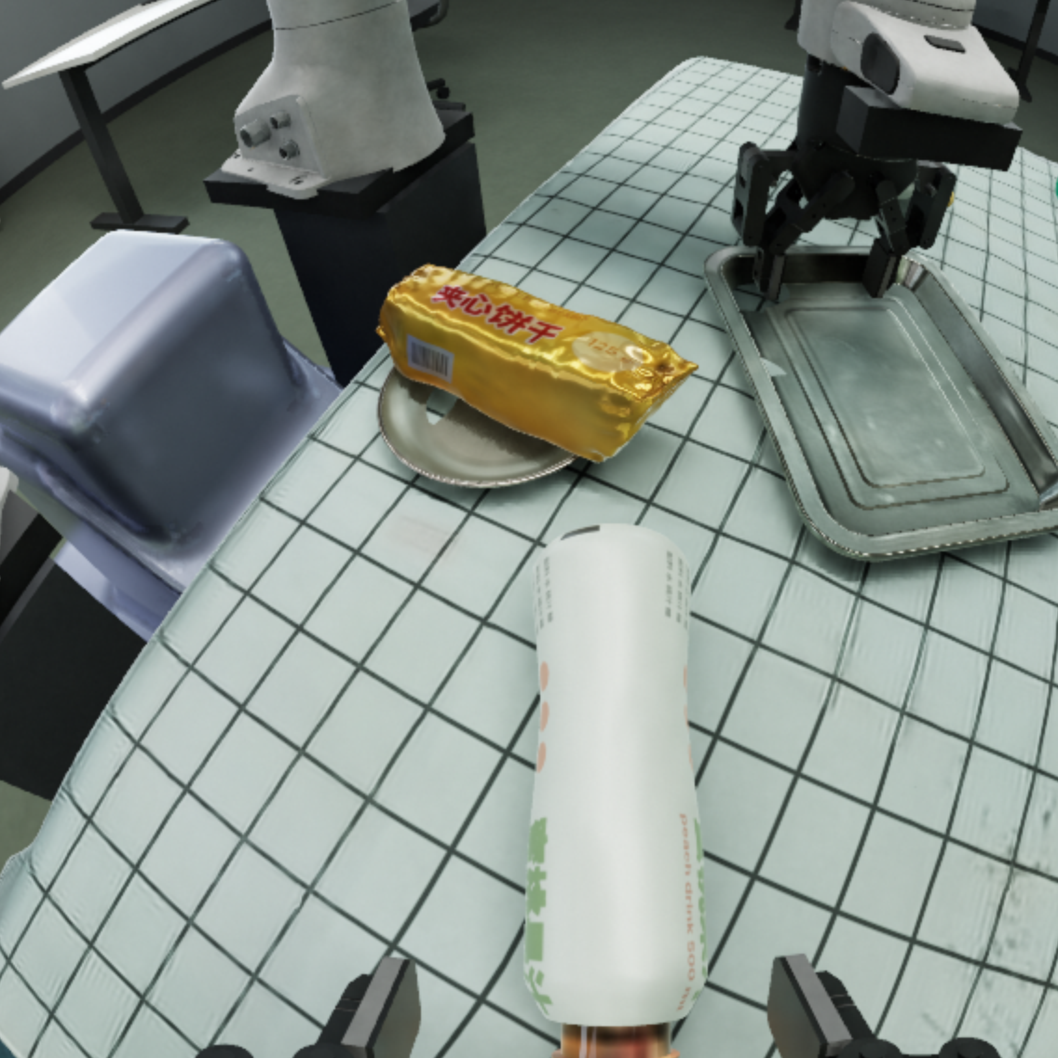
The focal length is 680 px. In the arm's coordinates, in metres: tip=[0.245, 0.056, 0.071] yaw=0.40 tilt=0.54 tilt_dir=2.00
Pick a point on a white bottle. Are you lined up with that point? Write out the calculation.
White bottle: at (600, 788)
Where the gripper would land: (594, 973)
Gap right in the picture ≈ 0.002 m
Gap up in the picture ≈ 0.058 m
Picture right, in the arm's axes = (cos(yaw), sin(yaw)) = (cos(0.40), sin(0.40)) = (0.921, 0.389)
Picture up, in the arm's axes = (-sin(yaw), cos(yaw)) = (-0.389, 0.921)
Move = gap right * picture right + gap up * picture up = 0.002 * (0.921, 0.389) + 0.058 * (-0.389, 0.921) = (-0.021, 0.054) m
Goal = tip + move = (0.245, 0.056) + (-0.021, 0.054) = (0.224, 0.110) m
Distance to move = sqrt((-0.021)^2 + 0.054^2) = 0.058 m
Lined up (within 0.02 m)? 0.058 >= 0.02, so no
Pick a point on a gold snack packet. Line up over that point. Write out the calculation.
Gold snack packet: at (533, 341)
Where the gripper would land: (594, 973)
Gap right in the picture ≈ -0.026 m
Gap up in the picture ≈ 0.256 m
Picture right, in the arm's axes = (cos(yaw), sin(yaw)) = (cos(0.40), sin(0.40)) = (0.921, 0.389)
Picture up, in the arm's axes = (-sin(yaw), cos(yaw)) = (-0.389, 0.921)
Move = gap right * picture right + gap up * picture up = -0.026 * (0.921, 0.389) + 0.256 * (-0.389, 0.921) = (-0.124, 0.226) m
Goal = tip + move = (0.245, 0.056) + (-0.124, 0.226) = (0.121, 0.282) m
Distance to move = sqrt((-0.124)^2 + 0.226^2) = 0.258 m
Lined up before the move (within 0.02 m)? 0.258 >= 0.02, so no
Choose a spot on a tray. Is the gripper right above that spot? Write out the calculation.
Tray: at (915, 379)
Where the gripper would land: (594, 973)
Gap right in the picture ≈ 0.197 m
Gap up in the picture ≈ 0.298 m
Picture right, in the arm's axes = (cos(yaw), sin(yaw)) = (cos(0.40), sin(0.40)) = (0.921, 0.389)
Picture up, in the arm's axes = (-sin(yaw), cos(yaw)) = (-0.389, 0.921)
Move = gap right * picture right + gap up * picture up = 0.197 * (0.921, 0.389) + 0.298 * (-0.389, 0.921) = (0.066, 0.351) m
Goal = tip + move = (0.245, 0.056) + (0.066, 0.351) = (0.311, 0.407) m
Distance to move = sqrt(0.066^2 + 0.351^2) = 0.357 m
Lined up (within 0.02 m)? 0.357 >= 0.02, so no
